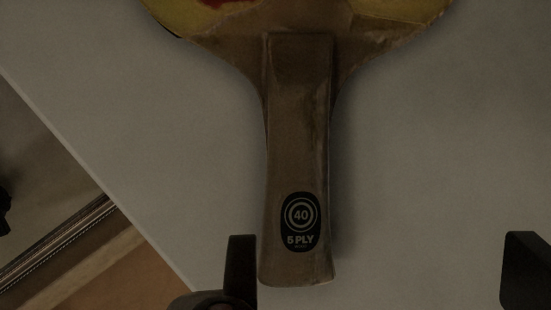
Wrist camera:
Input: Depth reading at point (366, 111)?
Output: 25.9 cm
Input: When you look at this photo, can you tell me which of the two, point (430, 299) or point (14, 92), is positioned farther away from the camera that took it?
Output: Point (14, 92)
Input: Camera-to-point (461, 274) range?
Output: 28.2 cm
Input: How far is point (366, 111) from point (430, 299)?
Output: 9.4 cm
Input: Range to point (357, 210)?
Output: 27.0 cm
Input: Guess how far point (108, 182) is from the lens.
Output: 25.8 cm
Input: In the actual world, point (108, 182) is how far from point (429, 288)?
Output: 15.0 cm
